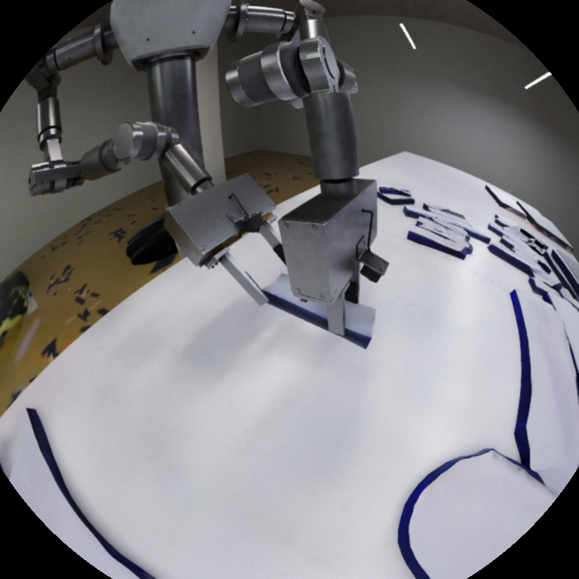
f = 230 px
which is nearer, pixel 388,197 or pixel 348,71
Of the two, pixel 388,197 and pixel 348,71, the one nearest the camera is pixel 348,71.
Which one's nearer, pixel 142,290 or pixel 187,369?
Between pixel 142,290 and pixel 187,369, the one that comes first in depth is pixel 187,369.
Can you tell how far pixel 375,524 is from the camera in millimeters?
In camera coordinates, pixel 375,524 has a depth of 179 mm.
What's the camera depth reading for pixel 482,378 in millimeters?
The estimated depth of pixel 482,378 from the camera is 321 mm.
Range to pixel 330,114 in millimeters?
Judging by eye, pixel 330,114 is 161 mm from the camera.
